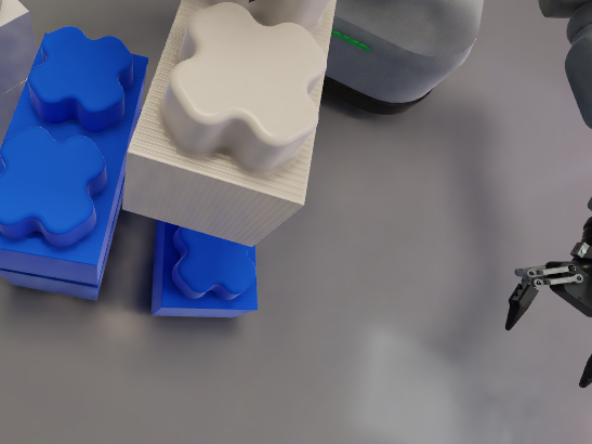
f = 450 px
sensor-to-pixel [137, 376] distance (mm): 758
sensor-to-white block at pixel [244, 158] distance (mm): 350
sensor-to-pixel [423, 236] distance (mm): 1067
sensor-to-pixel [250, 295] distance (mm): 717
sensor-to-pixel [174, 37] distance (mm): 372
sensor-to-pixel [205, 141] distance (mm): 330
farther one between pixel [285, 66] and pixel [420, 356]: pixel [420, 356]
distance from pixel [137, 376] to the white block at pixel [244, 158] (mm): 559
